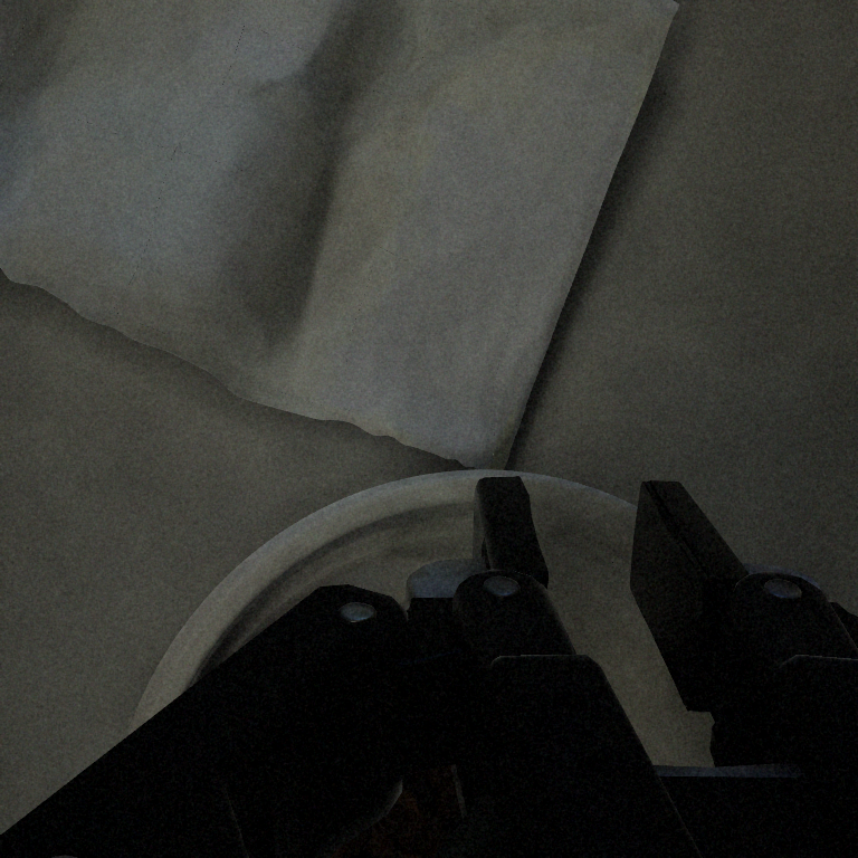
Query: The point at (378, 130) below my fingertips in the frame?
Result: no
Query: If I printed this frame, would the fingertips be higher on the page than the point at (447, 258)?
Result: no
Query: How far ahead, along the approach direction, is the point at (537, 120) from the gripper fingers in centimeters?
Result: around 11.5 cm
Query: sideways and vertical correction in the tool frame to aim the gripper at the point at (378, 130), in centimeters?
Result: 3.4 cm to the left, 6.3 cm up
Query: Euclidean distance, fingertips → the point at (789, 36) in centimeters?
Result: around 22.2 cm
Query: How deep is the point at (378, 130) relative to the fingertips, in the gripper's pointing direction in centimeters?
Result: around 10.0 cm
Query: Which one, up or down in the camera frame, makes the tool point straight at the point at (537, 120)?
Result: up
